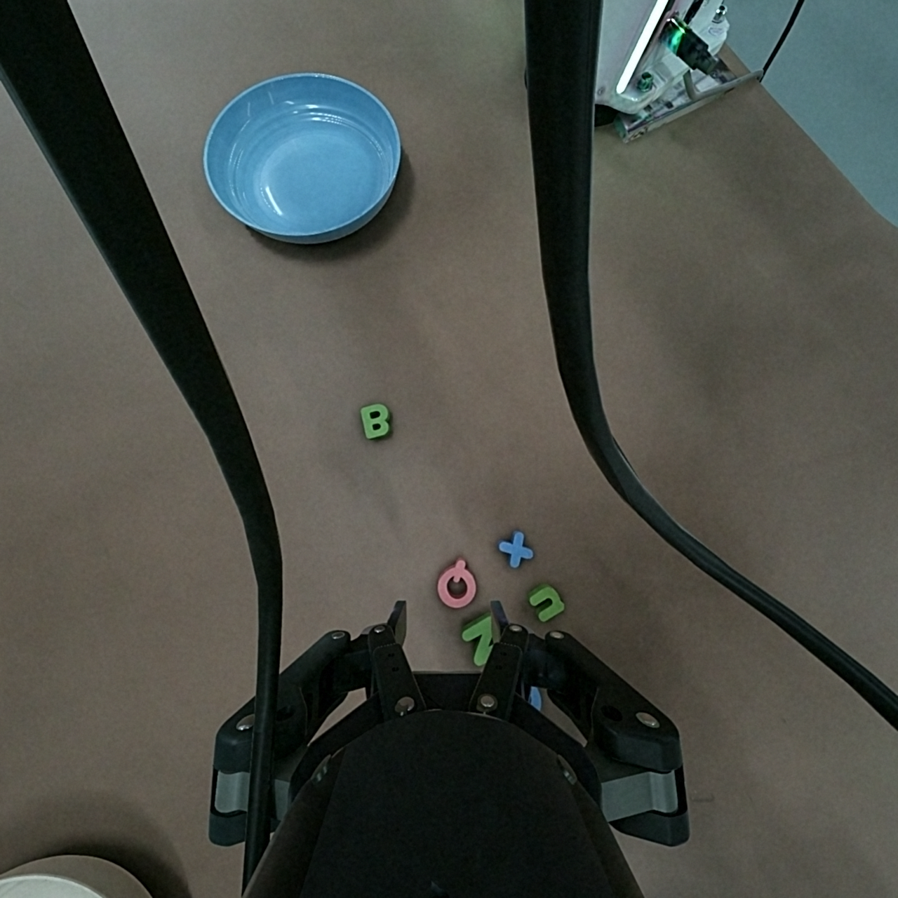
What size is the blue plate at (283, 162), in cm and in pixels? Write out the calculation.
True size ≈ 19.1 cm
Edge pixels: (211, 126), (392, 186)
Size in pixels = √((392 − 211)² + (186 − 126)²) = 191 px
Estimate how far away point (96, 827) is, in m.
0.207
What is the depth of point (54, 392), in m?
0.258
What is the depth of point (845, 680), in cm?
6.1
